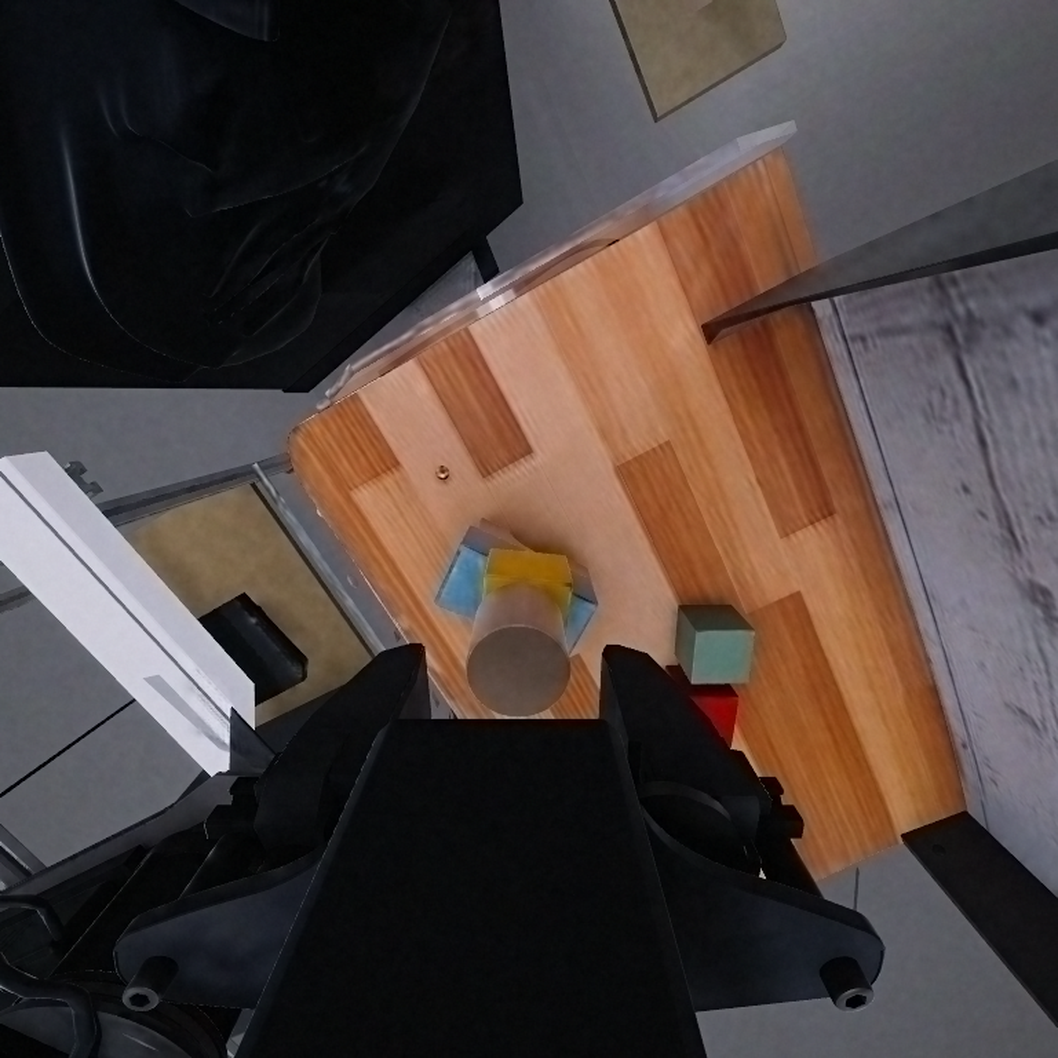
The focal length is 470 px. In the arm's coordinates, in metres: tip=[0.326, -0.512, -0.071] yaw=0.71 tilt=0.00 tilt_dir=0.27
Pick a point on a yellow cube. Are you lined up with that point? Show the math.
Yellow cube: at (499, 562)
Going straight down, the gripper lands at: (515, 671)
Offset right in the image ≈ -0.007 m
Offset up in the image ≈ 0.016 m
Image right, in the arm's axes = (cos(yaw), sin(yaw)) = (cos(0.71), sin(0.71)) = (0.758, 0.652)
Image up, in the arm's axes = (-sin(yaw), cos(yaw)) = (-0.652, 0.758)
Move = offset right × image right + offset up × image up = -0.007 × (0.758, 0.652) + 0.016 × (-0.652, 0.758) = (-0.016, 0.008) m
Goal = tip + move = (0.326, -0.512) + (-0.016, 0.008) = (0.310, -0.504) m
Distance to move = √((-0.016)² + 0.008²) = 0.018 m
Lined up (within 0.02 m)? 0.018 < 0.02, so yes
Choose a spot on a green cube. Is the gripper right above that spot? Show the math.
Green cube: at (711, 639)
Going straight down, the gripper lands at: (515, 671)
Offset right in the image ≈ 0.091 m
Offset up in the image ≈ -0.040 m (as if seen from straight overhead; perspective puts the point's pixel above the landing spot)
Image right, in the arm's axes = (cos(yaw), sin(yaw)) = (cos(0.71), sin(0.71)) = (0.758, 0.652)
Image up, in the arm's axes = (-sin(yaw), cos(yaw)) = (-0.652, 0.758)
Move = offset right × image right + offset up × image up = 0.091 × (0.758, 0.652) + (-0.040) × (-0.652, 0.758) = (0.095, 0.029) m
Goal = tip + move = (0.326, -0.512) + (0.095, 0.029) = (0.421, -0.483) m
Distance to move = √(0.095² + 0.029²) = 0.099 m
Lined up (within 0.02 m)? 0.099 ≥ 0.02, so no
